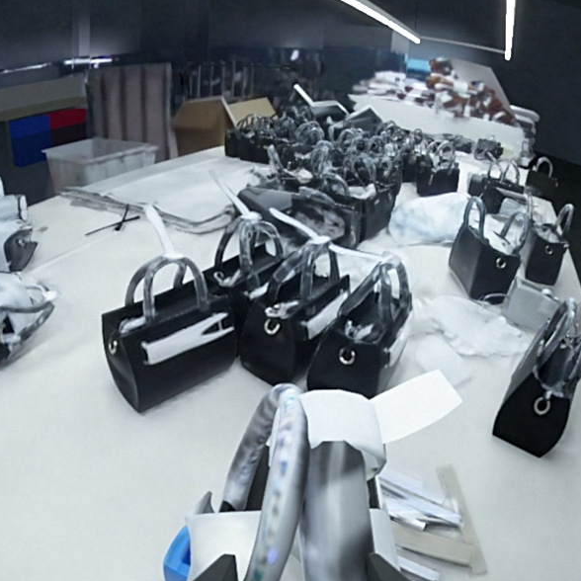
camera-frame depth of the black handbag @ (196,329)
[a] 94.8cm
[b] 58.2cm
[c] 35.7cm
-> b
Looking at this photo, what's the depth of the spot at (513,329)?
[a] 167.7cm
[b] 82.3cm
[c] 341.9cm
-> b
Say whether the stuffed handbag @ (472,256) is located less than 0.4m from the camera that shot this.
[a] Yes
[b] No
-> b
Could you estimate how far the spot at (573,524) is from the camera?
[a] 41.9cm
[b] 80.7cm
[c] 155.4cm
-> a
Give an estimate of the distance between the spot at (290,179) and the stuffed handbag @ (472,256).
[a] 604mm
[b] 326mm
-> a
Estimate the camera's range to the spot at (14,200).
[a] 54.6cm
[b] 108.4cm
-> b
